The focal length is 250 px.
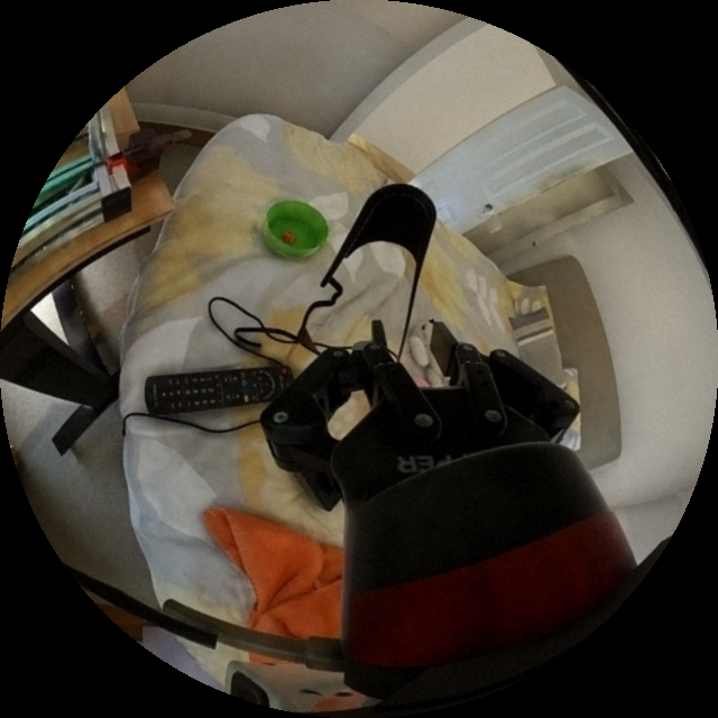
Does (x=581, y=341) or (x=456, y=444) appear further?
(x=581, y=341)

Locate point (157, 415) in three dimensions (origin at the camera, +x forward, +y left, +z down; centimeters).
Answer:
(22.4, 24.2, 6.8)

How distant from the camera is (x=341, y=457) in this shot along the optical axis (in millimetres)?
71

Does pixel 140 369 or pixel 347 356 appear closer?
pixel 347 356

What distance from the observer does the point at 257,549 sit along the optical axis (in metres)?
0.237

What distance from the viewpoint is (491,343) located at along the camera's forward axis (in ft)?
3.231

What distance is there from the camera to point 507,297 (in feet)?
4.588

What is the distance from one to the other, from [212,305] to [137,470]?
0.253 meters

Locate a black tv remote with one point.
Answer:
[244,390]

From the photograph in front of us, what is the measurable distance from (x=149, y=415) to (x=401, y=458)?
0.312m

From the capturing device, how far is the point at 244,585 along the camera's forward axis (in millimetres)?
237

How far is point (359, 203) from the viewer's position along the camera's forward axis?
0.591 metres

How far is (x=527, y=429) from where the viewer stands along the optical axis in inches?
2.97

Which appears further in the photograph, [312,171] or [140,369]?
[312,171]

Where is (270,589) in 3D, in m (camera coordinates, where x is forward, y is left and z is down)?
(0.219, 0.121, 0.316)

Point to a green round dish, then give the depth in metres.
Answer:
(303, 227), 0.446 metres

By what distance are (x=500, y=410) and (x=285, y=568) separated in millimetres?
344

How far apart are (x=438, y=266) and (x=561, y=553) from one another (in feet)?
2.962

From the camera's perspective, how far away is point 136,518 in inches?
7.39
